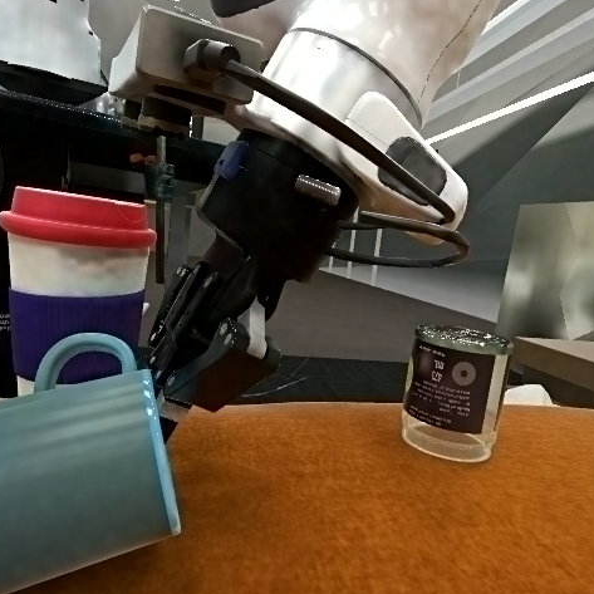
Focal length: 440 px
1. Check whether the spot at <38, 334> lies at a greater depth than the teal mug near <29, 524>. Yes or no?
Yes
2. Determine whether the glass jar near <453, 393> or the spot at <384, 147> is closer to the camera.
spot at <384, 147>
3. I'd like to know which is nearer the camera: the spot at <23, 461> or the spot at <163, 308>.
spot at <23, 461>
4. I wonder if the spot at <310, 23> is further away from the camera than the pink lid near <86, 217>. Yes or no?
No
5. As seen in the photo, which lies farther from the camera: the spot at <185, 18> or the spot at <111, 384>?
spot at <111, 384>
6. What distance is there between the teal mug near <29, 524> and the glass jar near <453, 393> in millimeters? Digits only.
296
